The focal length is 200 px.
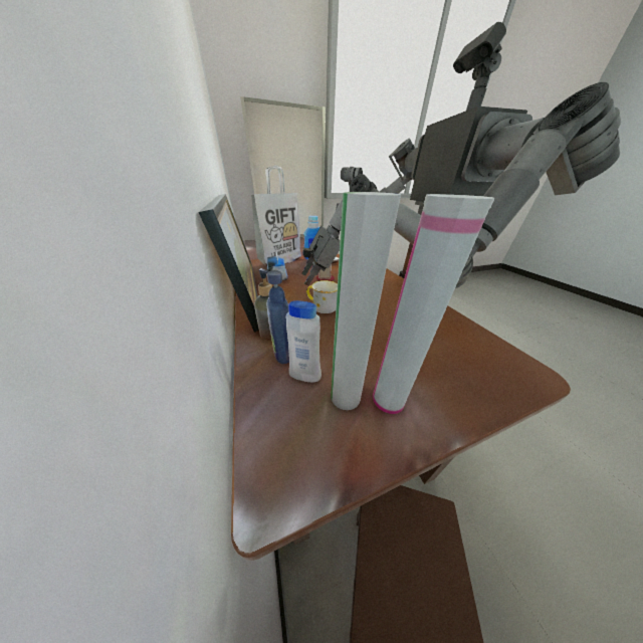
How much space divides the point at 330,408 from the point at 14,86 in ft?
1.567

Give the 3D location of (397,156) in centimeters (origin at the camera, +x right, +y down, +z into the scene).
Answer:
(39.2, -85.4, 104.7)

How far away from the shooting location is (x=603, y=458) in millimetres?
1034

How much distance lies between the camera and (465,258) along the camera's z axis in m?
0.244

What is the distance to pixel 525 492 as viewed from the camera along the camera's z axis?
0.913 meters

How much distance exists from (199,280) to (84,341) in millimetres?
275

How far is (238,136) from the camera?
155.3 centimetres

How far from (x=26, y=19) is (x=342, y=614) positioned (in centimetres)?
124.9

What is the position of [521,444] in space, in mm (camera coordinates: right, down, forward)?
(1070, 657, 1082)

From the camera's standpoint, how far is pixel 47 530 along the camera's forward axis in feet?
0.271

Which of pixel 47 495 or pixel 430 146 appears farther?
pixel 430 146

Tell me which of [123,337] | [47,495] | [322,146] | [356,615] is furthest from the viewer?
[322,146]

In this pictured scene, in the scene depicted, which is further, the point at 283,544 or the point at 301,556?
the point at 301,556

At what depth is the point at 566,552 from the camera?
768 mm

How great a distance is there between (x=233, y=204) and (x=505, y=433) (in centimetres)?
252.4

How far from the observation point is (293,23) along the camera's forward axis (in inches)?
52.92

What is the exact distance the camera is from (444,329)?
67.3 centimetres
